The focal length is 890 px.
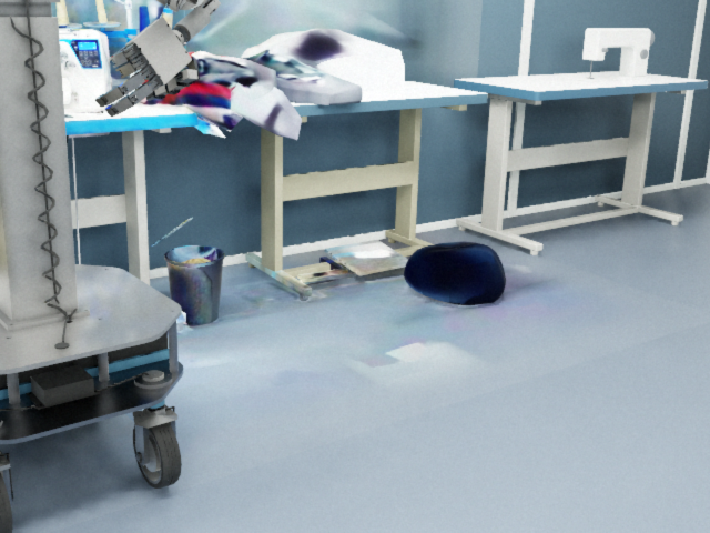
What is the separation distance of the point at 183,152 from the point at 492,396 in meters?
1.597

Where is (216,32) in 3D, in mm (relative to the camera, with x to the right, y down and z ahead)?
(-527, -891, 3378)

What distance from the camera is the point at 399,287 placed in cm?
346.4

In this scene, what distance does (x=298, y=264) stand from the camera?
12.137ft

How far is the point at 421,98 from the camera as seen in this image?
131.40 inches

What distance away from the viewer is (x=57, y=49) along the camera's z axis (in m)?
1.765

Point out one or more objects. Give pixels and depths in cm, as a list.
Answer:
- round waste bin (186, 288): 295.9 cm

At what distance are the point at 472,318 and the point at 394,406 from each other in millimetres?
779

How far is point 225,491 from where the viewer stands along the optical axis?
204.1 cm

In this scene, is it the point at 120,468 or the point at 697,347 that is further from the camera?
the point at 697,347

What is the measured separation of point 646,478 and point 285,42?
197.2 cm

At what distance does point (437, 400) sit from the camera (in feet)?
8.280

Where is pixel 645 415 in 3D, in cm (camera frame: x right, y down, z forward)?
(80.7, 41.5, 246.9)

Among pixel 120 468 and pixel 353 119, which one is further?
pixel 353 119

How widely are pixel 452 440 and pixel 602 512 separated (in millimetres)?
441

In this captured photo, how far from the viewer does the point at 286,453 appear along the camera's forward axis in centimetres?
221.3

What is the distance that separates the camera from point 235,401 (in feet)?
8.136

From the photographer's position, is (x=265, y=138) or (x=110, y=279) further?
(x=265, y=138)
